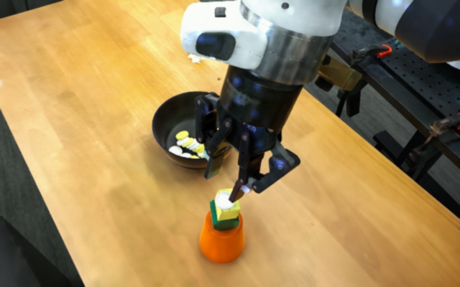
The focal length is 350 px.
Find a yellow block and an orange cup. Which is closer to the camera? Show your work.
Yellow block: pixel (220, 217), depth ≈ 47.9 cm
Orange cup: pixel (231, 242), depth ≈ 52.8 cm
Compare the depths: 47.9 < 52.8
Closer to the camera: yellow block
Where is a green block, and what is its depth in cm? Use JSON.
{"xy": [232, 224], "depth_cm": 50.5}
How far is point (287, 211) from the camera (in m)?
0.638
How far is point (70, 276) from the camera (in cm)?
126.5
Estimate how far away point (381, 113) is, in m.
1.849
